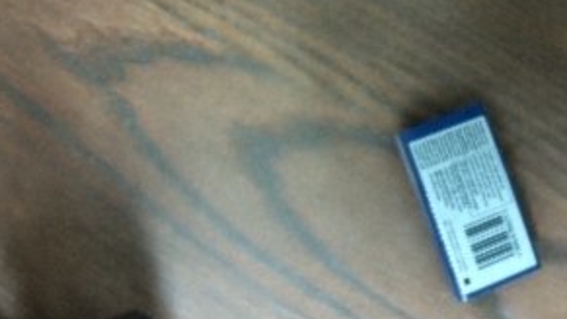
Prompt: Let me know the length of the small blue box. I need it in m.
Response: Best guess, 0.075 m.

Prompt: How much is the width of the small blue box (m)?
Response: Best guess: 0.040 m.

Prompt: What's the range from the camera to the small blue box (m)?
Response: Depth: 0.214 m.

